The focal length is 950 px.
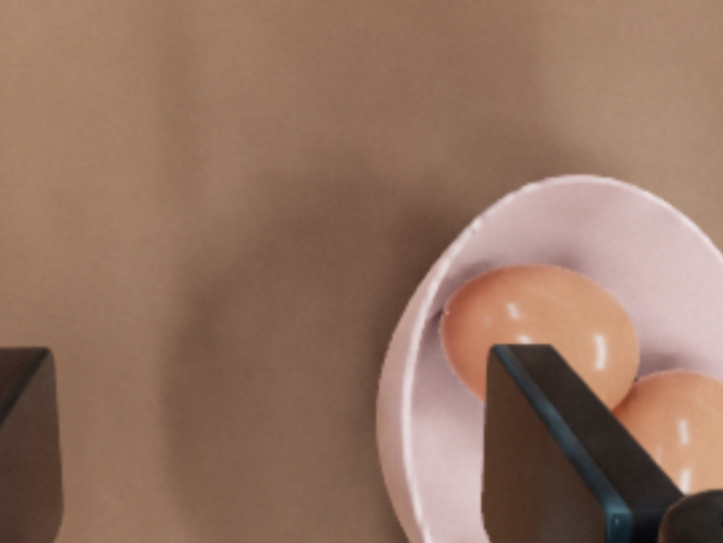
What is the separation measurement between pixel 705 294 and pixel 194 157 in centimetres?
14.1

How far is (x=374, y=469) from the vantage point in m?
0.25

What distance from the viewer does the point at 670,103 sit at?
0.33m

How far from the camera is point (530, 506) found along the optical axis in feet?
0.30

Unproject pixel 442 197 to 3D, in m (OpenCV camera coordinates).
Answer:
(0.022, -0.021, 0.273)

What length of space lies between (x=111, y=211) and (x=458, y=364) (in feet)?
0.30

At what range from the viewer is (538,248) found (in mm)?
262

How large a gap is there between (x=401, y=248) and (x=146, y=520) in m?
0.10

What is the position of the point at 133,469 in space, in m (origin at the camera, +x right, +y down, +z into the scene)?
(-0.052, 0.045, 0.216)

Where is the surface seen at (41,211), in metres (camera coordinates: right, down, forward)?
(-0.073, -0.014, 0.212)

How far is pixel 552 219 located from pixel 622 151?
0.246ft

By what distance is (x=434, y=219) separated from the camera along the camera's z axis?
271 mm

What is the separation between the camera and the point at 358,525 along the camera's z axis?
24.5 centimetres

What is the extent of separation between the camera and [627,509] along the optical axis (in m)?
0.07

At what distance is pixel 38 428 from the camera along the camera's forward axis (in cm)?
9.6

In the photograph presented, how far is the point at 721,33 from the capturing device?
0.35 m

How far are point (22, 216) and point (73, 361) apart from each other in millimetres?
35
